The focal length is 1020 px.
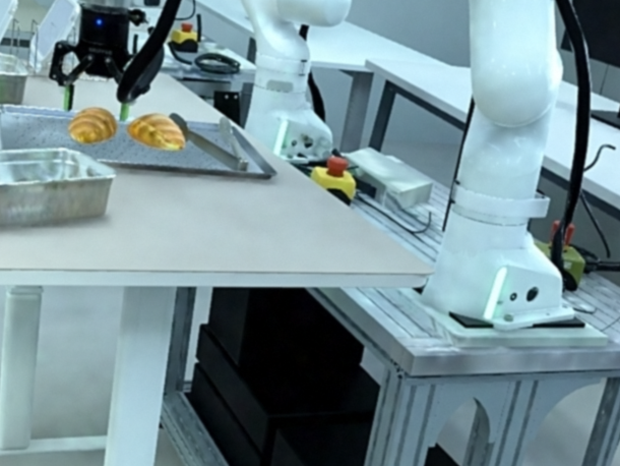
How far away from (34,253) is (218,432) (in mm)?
1228

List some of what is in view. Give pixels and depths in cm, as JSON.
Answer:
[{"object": "clear plastic lid", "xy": [3, 5], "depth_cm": 196.9}]

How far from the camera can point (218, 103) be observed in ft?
10.61

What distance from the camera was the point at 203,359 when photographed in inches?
91.42

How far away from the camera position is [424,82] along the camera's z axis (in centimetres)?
256.0

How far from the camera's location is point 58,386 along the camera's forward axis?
2.55 metres

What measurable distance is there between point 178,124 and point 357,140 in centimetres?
185.5

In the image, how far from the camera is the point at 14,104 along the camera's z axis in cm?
173.4

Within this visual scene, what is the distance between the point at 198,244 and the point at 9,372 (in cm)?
111.9

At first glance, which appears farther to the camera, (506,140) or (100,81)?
(100,81)

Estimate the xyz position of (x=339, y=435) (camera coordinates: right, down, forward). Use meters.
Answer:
(0.057, 0.389, 1.953)

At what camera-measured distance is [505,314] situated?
4.779 ft

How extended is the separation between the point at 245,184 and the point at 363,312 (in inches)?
9.95

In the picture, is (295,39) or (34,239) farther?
(295,39)

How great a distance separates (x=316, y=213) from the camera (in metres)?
1.41

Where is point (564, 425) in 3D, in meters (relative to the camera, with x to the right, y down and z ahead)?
(0.695, 0.527, 2.825)

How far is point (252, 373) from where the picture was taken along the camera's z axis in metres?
2.15

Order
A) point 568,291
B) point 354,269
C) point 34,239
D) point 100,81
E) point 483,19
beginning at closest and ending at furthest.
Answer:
point 34,239 → point 354,269 → point 483,19 → point 568,291 → point 100,81
